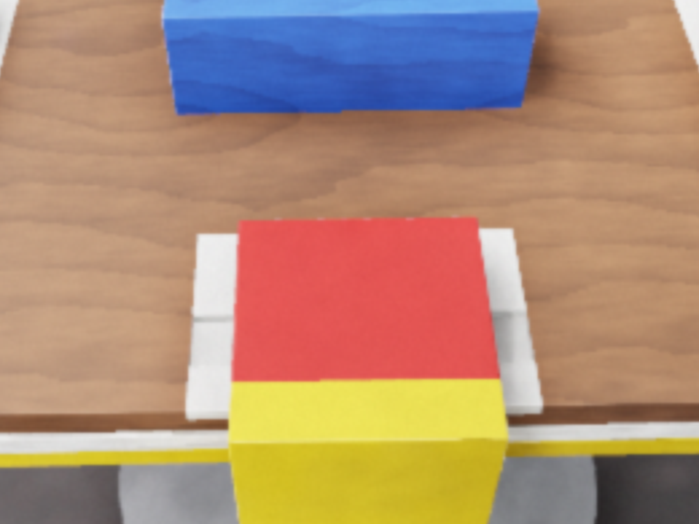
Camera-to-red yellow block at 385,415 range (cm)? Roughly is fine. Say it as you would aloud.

Ten centimetres

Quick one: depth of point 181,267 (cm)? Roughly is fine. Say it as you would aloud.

Twelve centimetres

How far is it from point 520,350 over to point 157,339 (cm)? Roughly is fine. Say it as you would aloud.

Four centimetres

